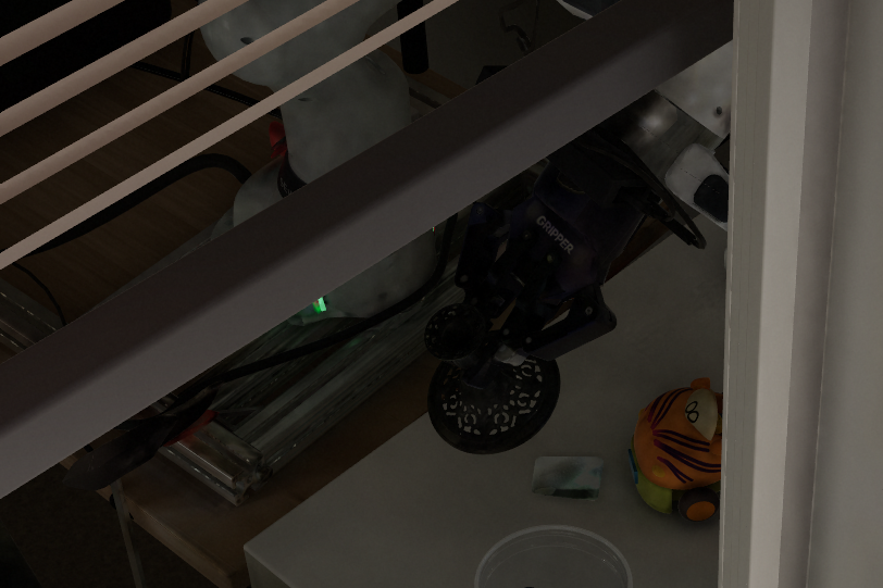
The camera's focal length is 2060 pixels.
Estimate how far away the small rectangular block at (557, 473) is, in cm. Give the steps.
Real size ≈ 4.9 cm
Opposite edges: (534, 471), (601, 479)
Size in pixels = √((601 - 534)² + (479 - 471)²) = 67 px
Depth = focal length × real size / size in pixels = 2060 × 4.9 / 67 = 150.7 cm
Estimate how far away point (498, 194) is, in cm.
202.2
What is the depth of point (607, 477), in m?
1.483
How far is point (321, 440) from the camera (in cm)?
183.0
